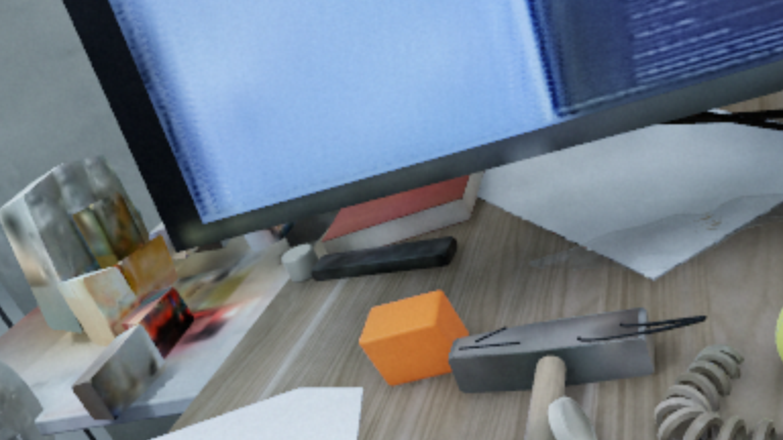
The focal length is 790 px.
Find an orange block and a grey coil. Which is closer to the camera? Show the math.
Orange block: at (390, 337), depth ≈ 63.0 cm
Grey coil: at (675, 404), depth ≈ 48.3 cm
Compare the depths: 48.3 < 63.0
Answer: grey coil
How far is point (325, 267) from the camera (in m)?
0.903
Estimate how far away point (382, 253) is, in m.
0.879
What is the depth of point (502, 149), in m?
0.577
